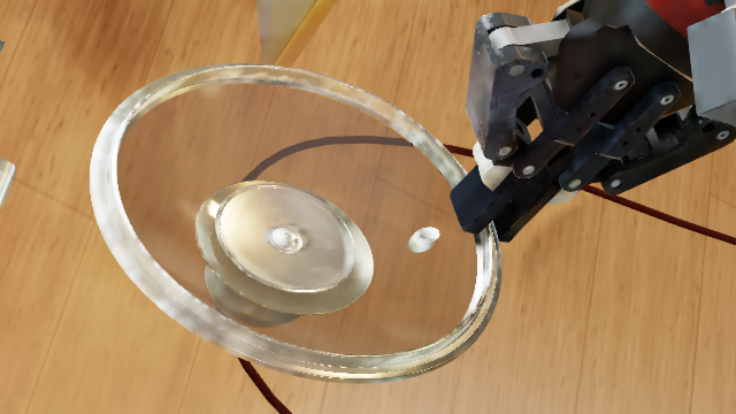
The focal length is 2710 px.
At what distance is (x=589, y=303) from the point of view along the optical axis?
295.3cm

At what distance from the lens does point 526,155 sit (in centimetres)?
108.1

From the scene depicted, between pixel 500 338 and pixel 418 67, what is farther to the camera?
pixel 418 67

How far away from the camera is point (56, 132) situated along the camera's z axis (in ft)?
8.889

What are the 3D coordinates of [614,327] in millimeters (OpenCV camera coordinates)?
(268, 131, 2947)

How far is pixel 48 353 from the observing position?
2.507 m

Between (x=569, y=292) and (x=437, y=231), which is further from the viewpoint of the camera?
(x=569, y=292)

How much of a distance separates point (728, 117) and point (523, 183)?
0.514 ft

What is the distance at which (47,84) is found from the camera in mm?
2750

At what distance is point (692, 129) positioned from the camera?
109.8 cm

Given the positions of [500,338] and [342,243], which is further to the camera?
[500,338]

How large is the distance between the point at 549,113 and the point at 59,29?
1.789m

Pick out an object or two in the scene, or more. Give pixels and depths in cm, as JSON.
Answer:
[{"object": "glass pot lid", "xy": [251, 223], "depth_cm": 109.6}]

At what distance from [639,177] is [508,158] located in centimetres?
6.1

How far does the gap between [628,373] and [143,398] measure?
2.027ft

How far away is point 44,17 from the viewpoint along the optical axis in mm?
2815

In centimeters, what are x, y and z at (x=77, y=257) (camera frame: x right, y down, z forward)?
(-27.9, 4.8, 260.9)

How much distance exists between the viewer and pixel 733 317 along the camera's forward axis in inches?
120.62
